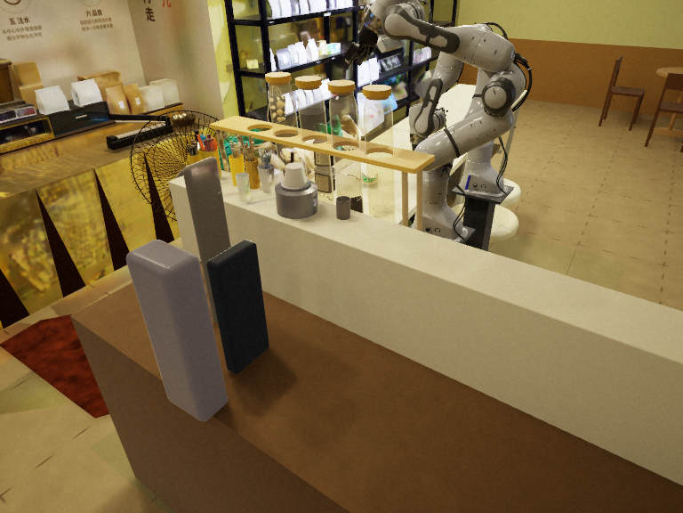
I'd like to know which is nearer the camera: the wooden jar rack at pixel x=237, y=124 or the white tapered container at pixel x=292, y=181. Format: JSON
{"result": "white tapered container"}
dist the standing fan at pixel x=160, y=160 to the white tapered container at pixel x=292, y=181 in meters? Format: JSON
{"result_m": 1.29}
How far into the scene is the point at x=495, y=217, counting from the camera in meters? Format: JSON
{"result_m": 2.76}
What is the range offset of the standing fan at pixel x=160, y=160 behind the glass jar at pixel x=341, y=109 in meters? Format: JSON
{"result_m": 0.96}
How far is the point at x=476, y=128 from where the picture was taken in meters? Format: JSON
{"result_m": 1.59}
In this picture, how far from the camera is the point at x=500, y=188 in meters? Format: JSON
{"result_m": 2.16}
Which of the point at x=480, y=195 and the point at x=311, y=150 is at the greater distance from the camera? Format: JSON
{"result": "point at x=480, y=195"}
